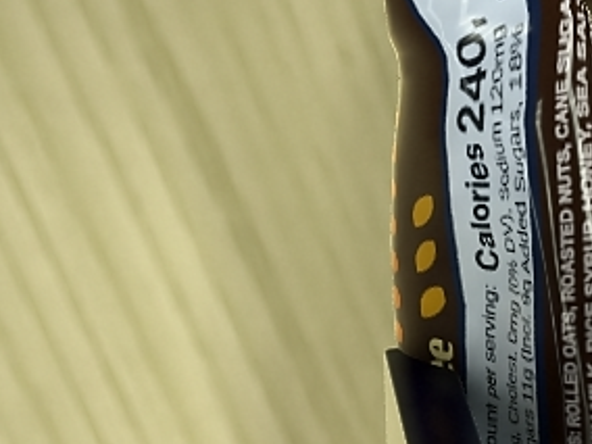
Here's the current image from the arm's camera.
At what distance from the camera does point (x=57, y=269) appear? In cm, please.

21.8

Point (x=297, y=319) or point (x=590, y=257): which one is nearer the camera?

point (x=590, y=257)

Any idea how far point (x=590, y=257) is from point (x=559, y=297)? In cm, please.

0.5

